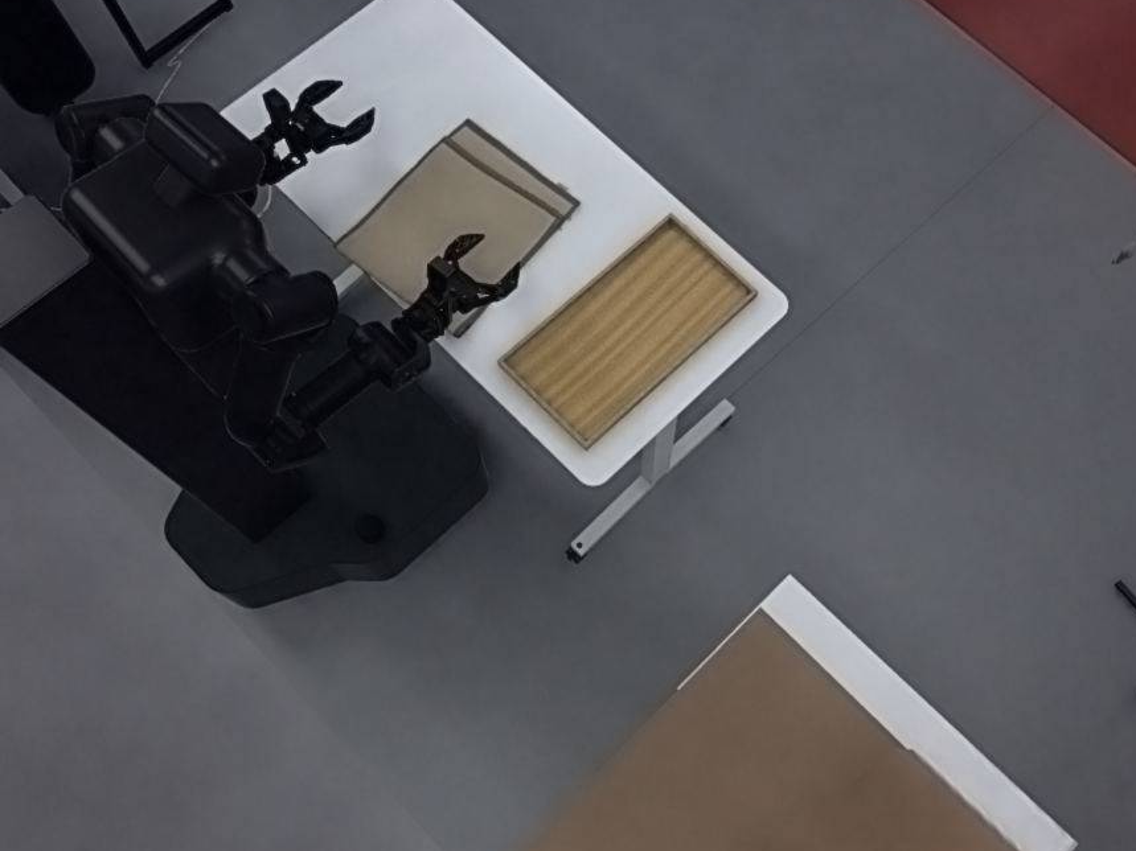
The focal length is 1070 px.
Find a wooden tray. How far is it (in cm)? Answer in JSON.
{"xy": [665, 321], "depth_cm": 224.3}
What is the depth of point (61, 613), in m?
2.770
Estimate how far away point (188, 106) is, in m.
1.587
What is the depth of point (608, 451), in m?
2.159
